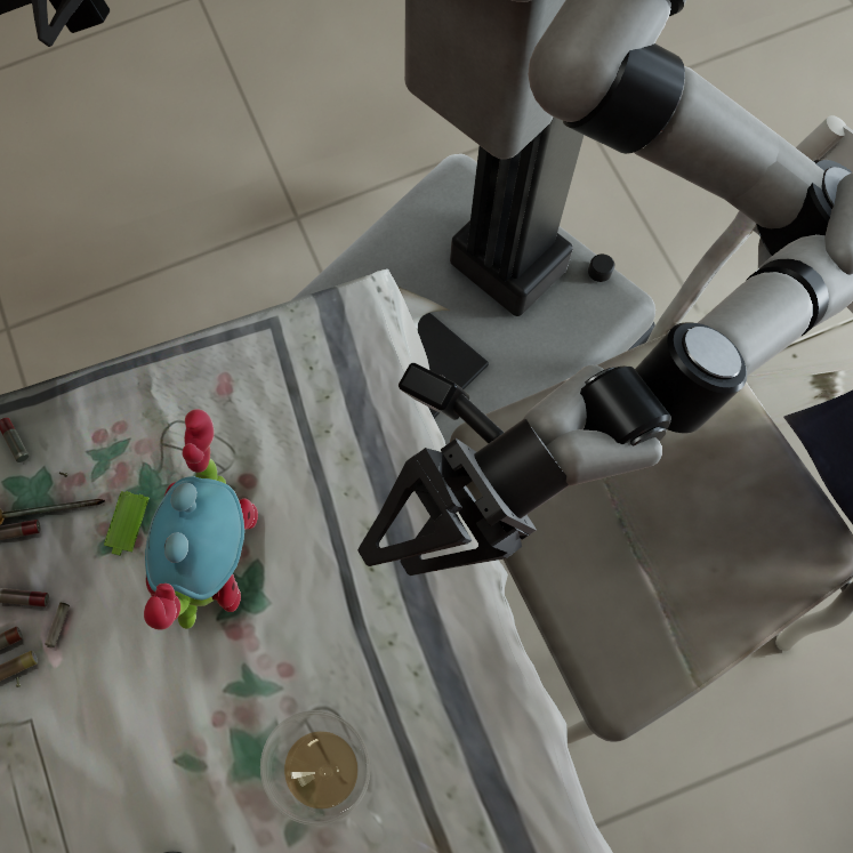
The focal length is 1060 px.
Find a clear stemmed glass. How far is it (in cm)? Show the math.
Pixel: (313, 761)
Edges: (315, 710), (315, 825)
Apparent span = 825 − 710 = 115 px
True span ≈ 8.7 cm
Distance from the camera = focal length × true span / apparent span = 1060 × 8.7 / 115 = 80.2 cm
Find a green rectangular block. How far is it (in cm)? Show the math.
Pixel: (120, 533)
Edges: (116, 554), (134, 494)
Apparent span = √((134 − 116)² + (554 − 494)²) = 63 px
True span ≈ 6.3 cm
Distance from the camera = focal length × true span / apparent span = 1060 × 6.3 / 63 = 106.0 cm
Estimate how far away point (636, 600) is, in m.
1.33
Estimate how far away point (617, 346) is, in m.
1.75
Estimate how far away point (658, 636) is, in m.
1.32
